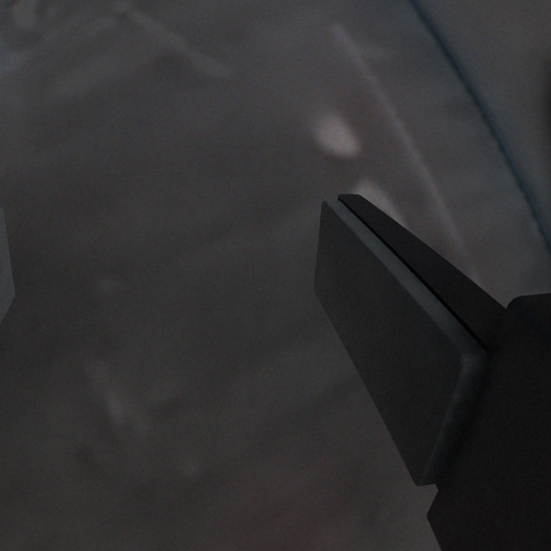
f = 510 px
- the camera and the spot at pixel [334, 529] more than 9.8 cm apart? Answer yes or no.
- Yes
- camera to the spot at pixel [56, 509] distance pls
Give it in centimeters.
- Roughly 12.4 cm.
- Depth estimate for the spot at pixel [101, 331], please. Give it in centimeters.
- 13.3 cm or so.
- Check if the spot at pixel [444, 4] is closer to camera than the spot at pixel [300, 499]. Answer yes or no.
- No
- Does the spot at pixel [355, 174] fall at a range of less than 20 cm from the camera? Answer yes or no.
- Yes
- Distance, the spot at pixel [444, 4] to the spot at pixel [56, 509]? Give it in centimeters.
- ~21.6 cm
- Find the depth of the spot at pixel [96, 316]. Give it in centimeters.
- It's 13.3 cm away.
